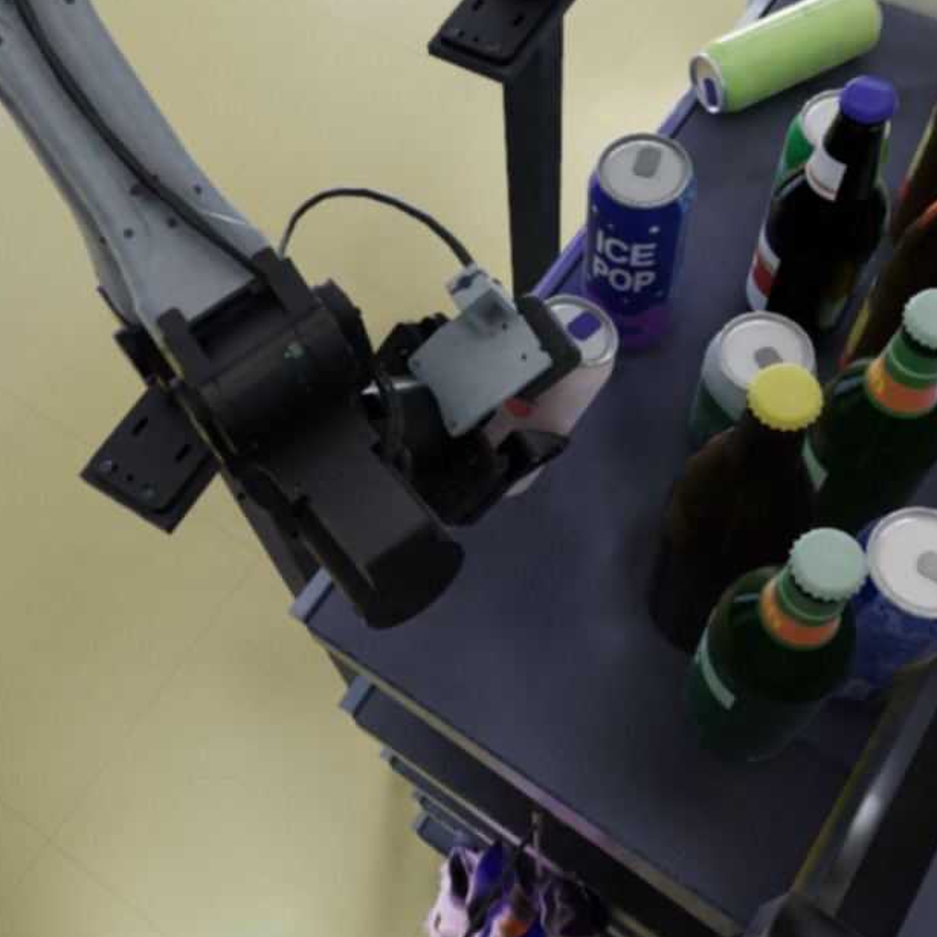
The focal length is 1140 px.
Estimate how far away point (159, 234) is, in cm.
47.6
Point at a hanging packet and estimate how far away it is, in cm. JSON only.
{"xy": [569, 907], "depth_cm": 87.5}
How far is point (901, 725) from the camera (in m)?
0.606
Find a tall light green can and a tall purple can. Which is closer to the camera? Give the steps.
Tall light green can: at (808, 35), depth ≈ 87.7 cm
Tall purple can: at (634, 243), depth ≈ 70.2 cm
Compare the depths: 70.2 < 87.7
Closer: tall purple can
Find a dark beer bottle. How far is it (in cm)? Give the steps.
Position in the image: (808, 214)
Edge pixels: (779, 184), (886, 230)
Size in pixels = √((886 - 779)² + (230 - 184)²) = 116 px
Physical size ≈ 7.0 cm
Distance = focal length · physical size / size in pixels = 1140 · 7.0 / 116 = 68.8 cm
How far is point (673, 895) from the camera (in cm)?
69.9
